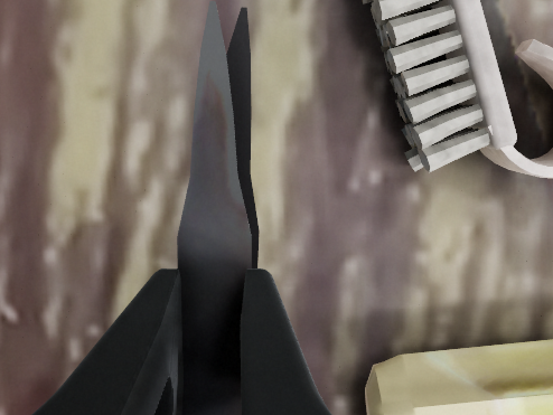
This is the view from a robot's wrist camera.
Distance (point (436, 206), the small brush @ (474, 72)):
0.030 metres.
point (436, 206)/the small brush @ (474, 72) farther from lens:
Point (436, 206).
camera depth of point (334, 276):
0.147 metres.
point (94, 123) distance from viewpoint:
0.143 metres.
true distance point (476, 145) to point (434, 159):
0.008 metres.
